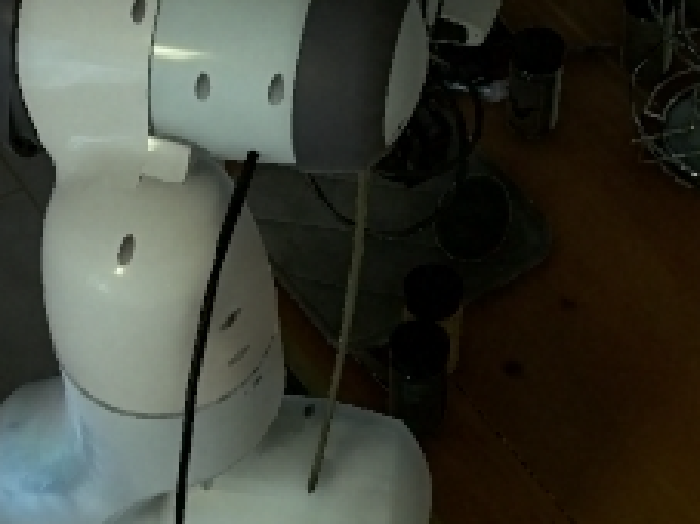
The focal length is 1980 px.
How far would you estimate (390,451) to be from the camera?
109.5 centimetres

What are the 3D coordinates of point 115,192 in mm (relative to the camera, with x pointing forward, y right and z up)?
(880, -103, 31)

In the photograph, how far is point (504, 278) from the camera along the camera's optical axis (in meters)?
1.552

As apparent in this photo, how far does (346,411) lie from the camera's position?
1117 millimetres

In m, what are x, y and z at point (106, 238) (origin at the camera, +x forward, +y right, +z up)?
(0.873, -0.106, 0.010)

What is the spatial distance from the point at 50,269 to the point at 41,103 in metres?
0.075

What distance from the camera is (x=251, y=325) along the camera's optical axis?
3.040 feet

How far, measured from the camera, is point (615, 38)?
1.730m

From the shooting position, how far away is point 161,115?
87.4 cm

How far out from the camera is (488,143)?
5.421ft

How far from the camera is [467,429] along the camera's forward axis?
146.9cm

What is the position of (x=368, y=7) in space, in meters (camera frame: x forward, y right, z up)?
(0.853, 0.008, 0.110)

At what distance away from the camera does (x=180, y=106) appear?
0.868m
